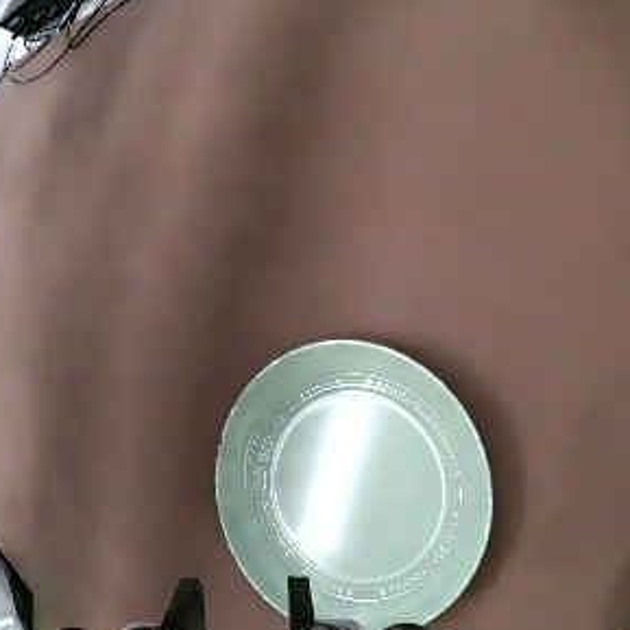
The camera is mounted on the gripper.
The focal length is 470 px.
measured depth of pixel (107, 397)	456 millimeters
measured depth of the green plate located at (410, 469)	284 millimeters
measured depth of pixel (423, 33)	326 millimeters
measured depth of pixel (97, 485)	451 millimeters
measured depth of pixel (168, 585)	379 millimeters
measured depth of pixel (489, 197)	287 millimeters
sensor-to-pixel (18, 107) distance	765 millimeters
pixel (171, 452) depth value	397 millimeters
